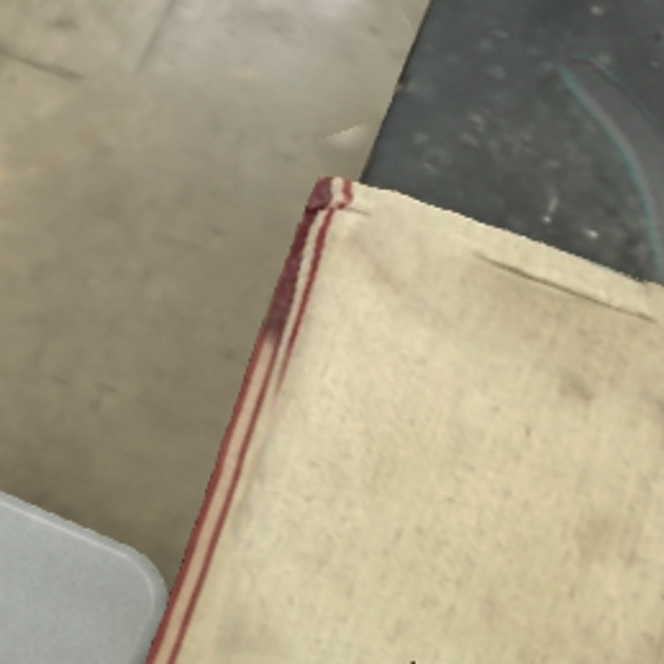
checking depth order, the spot at column 73, row 421 or the spot at column 557, row 434 nearer the camera?
[1] the spot at column 557, row 434 [2] the spot at column 73, row 421
1
Depth estimate for the spot at column 147, row 370, please.
[1] 0.184m [2] 0.672m [3] 0.351m [4] 1.286m
4
Guess how far the spot at column 375, row 378 is from the lens.
[1] 0.549m [2] 0.321m
2
Compute the norm of the vector from the spot at column 375, row 378 to the spot at column 342, row 488.
[1] 0.036m [2] 0.023m [3] 0.014m
1
please estimate depth for the spot at column 137, row 488
[1] 1.232m [2] 0.422m [3] 0.862m [4] 0.604m
1
Checking: how far is the spot at column 342, row 488 from my camera right now?
[1] 0.160m [2] 0.309m [3] 0.083m
2
Report the depth value at the spot at column 626, row 498.
[1] 0.320m [2] 0.093m [3] 0.173m
1
Tell me the distance between the spot at column 147, row 370 and the spot at column 137, row 488.
[1] 0.219m [2] 0.150m
2
